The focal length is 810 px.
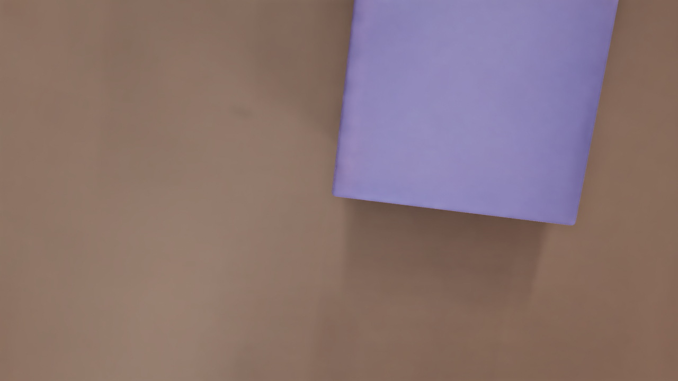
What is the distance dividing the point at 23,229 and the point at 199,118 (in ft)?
0.234

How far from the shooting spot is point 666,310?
26.6cm

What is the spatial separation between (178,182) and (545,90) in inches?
4.97

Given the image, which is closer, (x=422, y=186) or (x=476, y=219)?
(x=422, y=186)

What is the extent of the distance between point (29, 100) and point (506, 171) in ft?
0.509

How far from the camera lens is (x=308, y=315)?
0.273m

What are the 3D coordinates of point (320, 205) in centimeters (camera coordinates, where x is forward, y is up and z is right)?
(26.3, -0.5, -0.6)

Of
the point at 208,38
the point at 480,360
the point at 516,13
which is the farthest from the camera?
the point at 480,360

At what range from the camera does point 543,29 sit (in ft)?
0.614

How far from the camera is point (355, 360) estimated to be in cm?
27.6

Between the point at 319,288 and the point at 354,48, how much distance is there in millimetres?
104

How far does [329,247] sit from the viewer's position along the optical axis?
26.7 cm

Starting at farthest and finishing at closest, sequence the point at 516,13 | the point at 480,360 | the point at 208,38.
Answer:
1. the point at 480,360
2. the point at 208,38
3. the point at 516,13

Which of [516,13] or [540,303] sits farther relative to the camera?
[540,303]

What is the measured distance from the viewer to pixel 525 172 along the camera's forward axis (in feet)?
0.641

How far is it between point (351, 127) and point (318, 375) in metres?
0.115

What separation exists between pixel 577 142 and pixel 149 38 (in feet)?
0.444

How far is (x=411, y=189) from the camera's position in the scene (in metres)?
0.198

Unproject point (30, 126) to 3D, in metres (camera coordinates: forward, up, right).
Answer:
(0.262, 0.021, -0.099)

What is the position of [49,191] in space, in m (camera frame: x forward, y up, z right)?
(0.266, 0.000, -0.095)

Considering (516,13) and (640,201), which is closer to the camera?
(516,13)

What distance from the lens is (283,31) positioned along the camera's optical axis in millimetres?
251

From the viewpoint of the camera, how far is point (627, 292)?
0.266 metres
